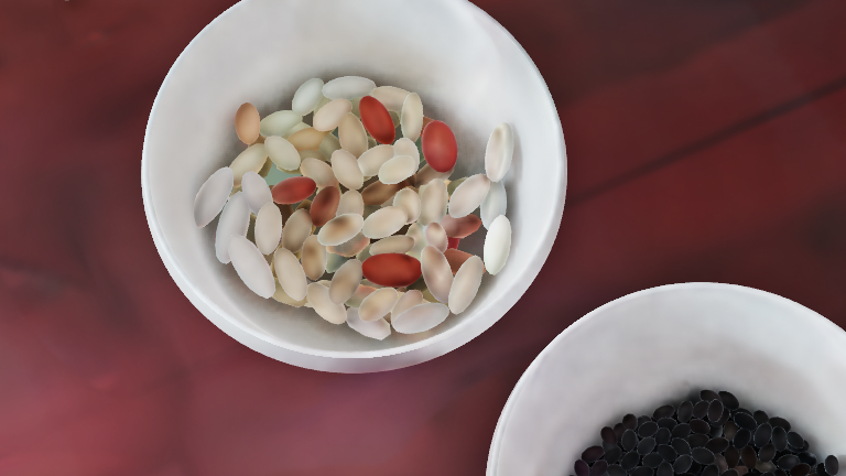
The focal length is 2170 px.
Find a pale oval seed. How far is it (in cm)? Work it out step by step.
Pixel: (231, 225)
Edges: (223, 263), (241, 191)
Size in pixels = √((241 − 223)² + (263 − 191)²) = 74 px
Physical size ≈ 2.3 cm
Distance = focal length × physical size ÷ size in pixels = 2170 × 2.3 ÷ 74 = 67.4 cm
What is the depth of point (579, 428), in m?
0.628
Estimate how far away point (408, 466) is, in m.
0.642
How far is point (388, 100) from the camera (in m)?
0.660
